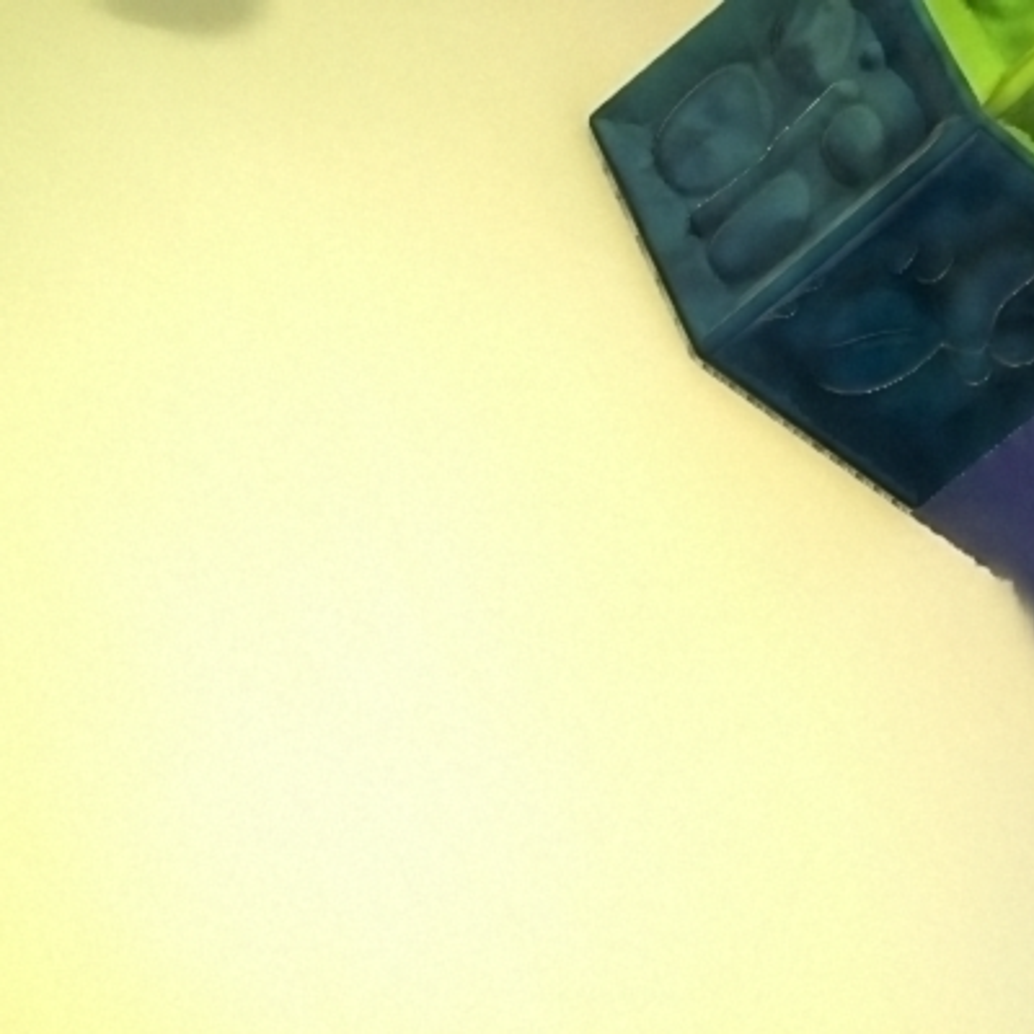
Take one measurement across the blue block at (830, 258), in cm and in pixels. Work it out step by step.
True span ≈ 5.4 cm
Opposite edges: (716, 369), (984, 111)
Span in the image = sqrt((984 - 716)^2 + (369 - 111)^2) = 372 px
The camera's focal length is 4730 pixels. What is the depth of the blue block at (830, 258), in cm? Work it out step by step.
Distance from the camera = focal length * true span / span in the image = 4730 * 5.4 / 372 = 68.7 cm
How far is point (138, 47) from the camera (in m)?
0.566
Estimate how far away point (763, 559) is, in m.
0.630
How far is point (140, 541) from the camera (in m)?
0.471
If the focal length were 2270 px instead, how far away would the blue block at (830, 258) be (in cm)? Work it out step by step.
Distance from the camera = focal length * true span / span in the image = 2270 * 5.4 / 372 = 33.0 cm
